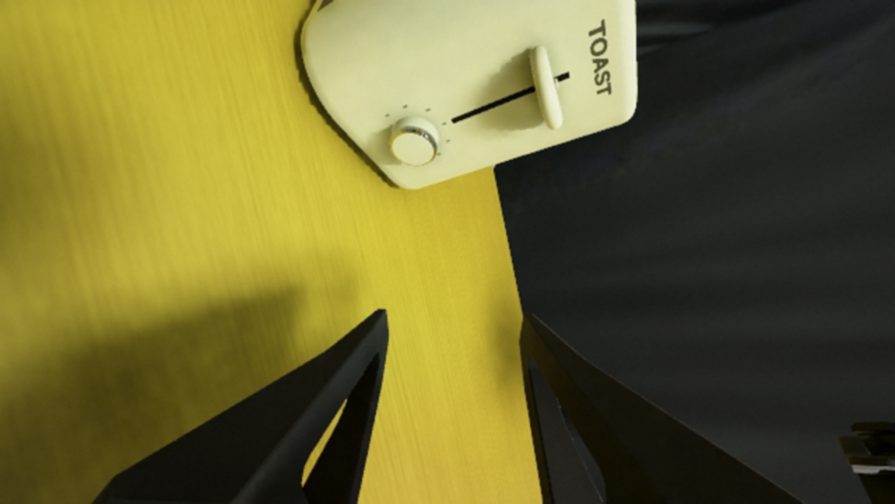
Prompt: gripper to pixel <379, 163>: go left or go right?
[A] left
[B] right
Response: A

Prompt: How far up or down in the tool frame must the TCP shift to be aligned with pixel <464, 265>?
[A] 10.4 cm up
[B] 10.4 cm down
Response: B

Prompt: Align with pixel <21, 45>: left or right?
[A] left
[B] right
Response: A

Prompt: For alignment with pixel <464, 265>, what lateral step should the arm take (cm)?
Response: 1.0 cm right

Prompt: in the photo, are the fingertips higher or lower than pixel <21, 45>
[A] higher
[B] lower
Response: B

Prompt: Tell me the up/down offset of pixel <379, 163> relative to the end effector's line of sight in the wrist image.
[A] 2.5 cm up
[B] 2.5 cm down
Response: A

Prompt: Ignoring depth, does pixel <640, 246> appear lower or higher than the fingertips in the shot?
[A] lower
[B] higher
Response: B

